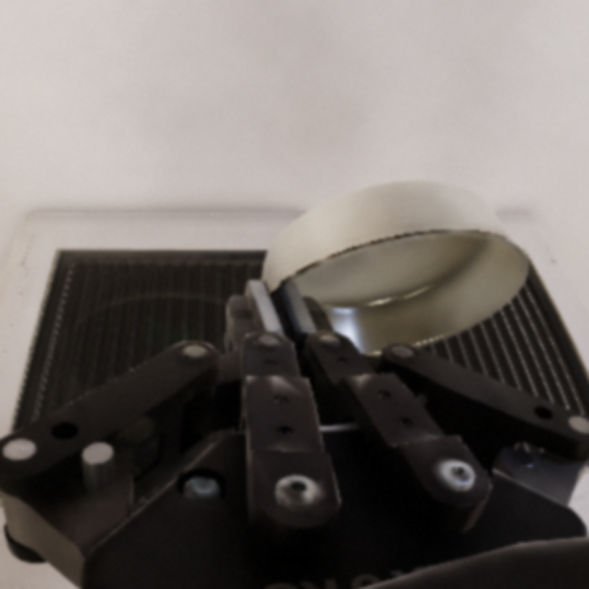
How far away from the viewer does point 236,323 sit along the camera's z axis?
0.15m

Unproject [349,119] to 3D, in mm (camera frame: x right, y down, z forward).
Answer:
(44, -128, 382)

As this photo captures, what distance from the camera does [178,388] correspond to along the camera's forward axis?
105 millimetres

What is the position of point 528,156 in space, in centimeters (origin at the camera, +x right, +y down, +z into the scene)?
(21.2, -11.2, 43.2)

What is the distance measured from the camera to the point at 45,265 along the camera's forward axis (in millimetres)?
363

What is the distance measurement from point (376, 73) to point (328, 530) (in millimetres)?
347

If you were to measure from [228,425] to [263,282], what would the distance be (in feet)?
0.18

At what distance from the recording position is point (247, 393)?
0.10 metres

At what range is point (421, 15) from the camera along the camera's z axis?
1.071 feet

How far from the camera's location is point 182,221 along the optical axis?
0.41 meters

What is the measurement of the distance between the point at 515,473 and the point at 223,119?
1.073 ft

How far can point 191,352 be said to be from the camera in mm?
116

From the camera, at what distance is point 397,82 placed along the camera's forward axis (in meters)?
0.36

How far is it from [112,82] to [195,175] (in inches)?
3.94

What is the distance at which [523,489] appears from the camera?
0.294 feet

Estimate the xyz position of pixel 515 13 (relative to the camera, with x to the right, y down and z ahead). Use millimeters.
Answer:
(173, -193, 332)
